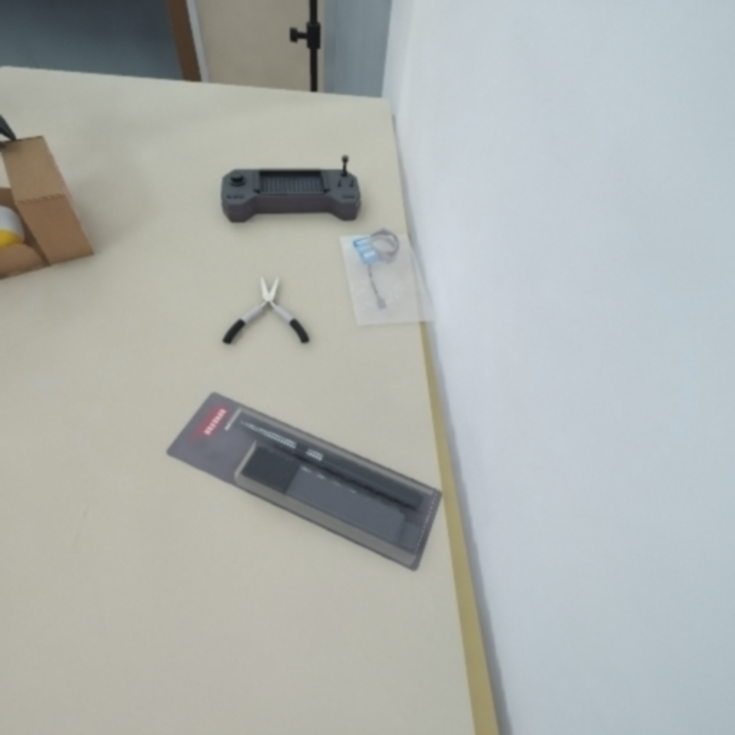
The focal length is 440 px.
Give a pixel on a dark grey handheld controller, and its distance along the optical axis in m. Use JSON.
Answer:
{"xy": [239, 185], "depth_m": 0.687}

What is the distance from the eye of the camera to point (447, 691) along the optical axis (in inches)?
14.42

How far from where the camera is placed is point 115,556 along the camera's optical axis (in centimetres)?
40.2

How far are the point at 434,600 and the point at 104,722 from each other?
0.908ft

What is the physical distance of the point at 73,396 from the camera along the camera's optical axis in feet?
1.608

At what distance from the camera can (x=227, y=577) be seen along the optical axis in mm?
400

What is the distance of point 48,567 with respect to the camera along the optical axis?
0.392 m

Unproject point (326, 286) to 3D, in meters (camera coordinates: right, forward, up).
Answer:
(-0.058, 0.625, 0.115)

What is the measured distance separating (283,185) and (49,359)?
1.383 ft

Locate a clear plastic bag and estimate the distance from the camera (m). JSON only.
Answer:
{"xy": [373, 299], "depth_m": 0.608}

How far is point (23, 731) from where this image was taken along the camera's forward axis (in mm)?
328

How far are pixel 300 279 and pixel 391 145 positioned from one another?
414 mm

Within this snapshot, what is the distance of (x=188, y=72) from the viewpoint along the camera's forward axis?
1.518m

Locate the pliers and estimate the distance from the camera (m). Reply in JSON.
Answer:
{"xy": [231, 333], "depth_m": 0.548}

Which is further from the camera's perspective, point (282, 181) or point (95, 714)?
point (282, 181)

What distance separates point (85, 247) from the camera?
604 mm

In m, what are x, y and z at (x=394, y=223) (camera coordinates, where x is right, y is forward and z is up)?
(0.044, 0.723, 0.237)

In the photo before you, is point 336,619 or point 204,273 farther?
point 204,273

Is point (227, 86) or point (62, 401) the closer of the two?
point (62, 401)

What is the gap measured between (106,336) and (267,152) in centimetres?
46.7
